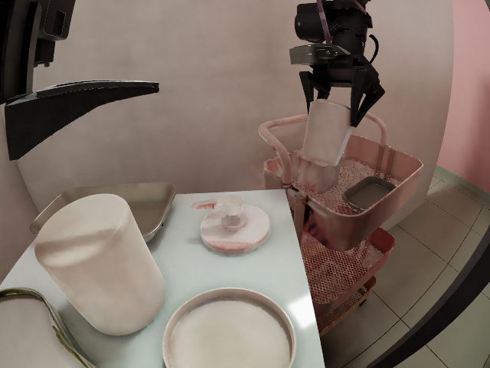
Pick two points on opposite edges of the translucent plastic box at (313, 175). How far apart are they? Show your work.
True size ≈ 11.6 cm
Endpoints: (298, 175), (339, 176)
Size in pixels = √((339 - 298)² + (176 - 175)²) = 41 px
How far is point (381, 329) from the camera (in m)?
0.773
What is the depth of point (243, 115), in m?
0.564
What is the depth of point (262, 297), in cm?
15.0
